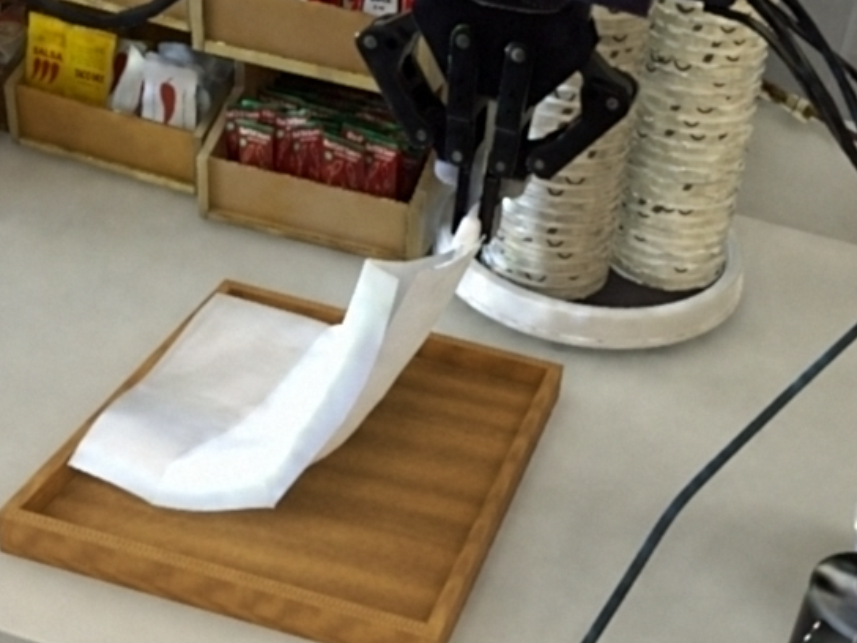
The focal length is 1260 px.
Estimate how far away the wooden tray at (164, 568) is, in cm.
62.9
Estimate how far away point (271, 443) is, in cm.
67.4
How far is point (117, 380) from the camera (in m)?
0.759
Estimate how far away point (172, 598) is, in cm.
62.3
